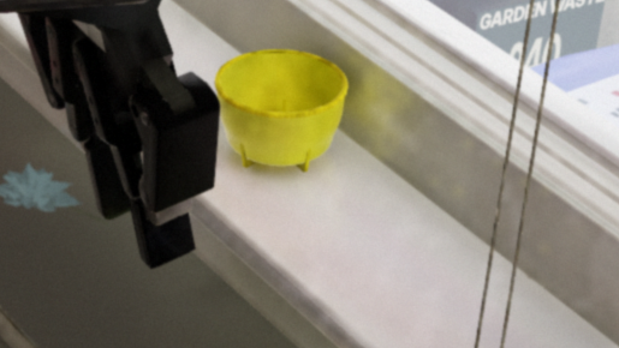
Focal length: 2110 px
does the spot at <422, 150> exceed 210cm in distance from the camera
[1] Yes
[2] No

2

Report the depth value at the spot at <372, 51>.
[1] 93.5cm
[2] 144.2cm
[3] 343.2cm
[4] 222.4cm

1

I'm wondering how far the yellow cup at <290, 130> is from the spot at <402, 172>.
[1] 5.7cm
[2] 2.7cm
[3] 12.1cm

1

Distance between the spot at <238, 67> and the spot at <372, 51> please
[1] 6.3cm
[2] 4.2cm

1

